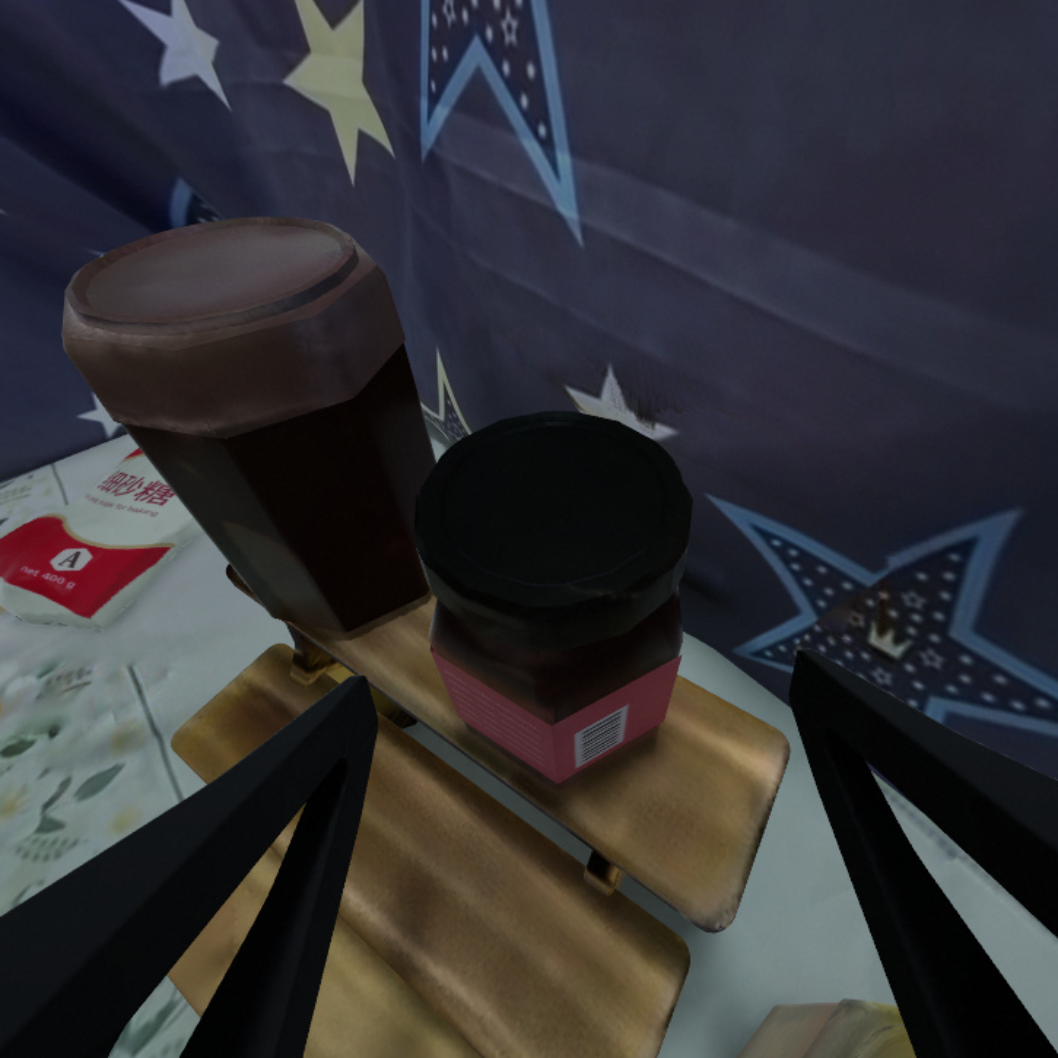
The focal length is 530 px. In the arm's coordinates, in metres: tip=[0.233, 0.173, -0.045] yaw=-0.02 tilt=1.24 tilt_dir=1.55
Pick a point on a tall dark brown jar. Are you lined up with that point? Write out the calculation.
Tall dark brown jar: pixel (333, 556)
Where the gripper would land if it went straight down: (585, 771)
Error right in the image ≈ -0.069 m
Error up in the image ≈ 0.050 m
Image right, in the arm's axes = (cos(yaw), sin(yaw)) = (cos(-0.02), sin(-0.02)) = (1.000, -0.020)
Image up, in the arm's axes = (-sin(yaw), cos(yaw)) = (0.020, 1.000)
Move = error right · image right + error up · image up = -0.069 · (1.000, -0.020) + 0.050 · (0.020, 1.000) = (-0.068, 0.051) m
New position = tip + move = (0.233, 0.173) + (-0.068, 0.051) = (0.165, 0.224) m
Length of the move = √((-0.068)² + 0.051²) = 0.085 m
Lined up (within 0.02 m)? 0.085 ≥ 0.02, so no
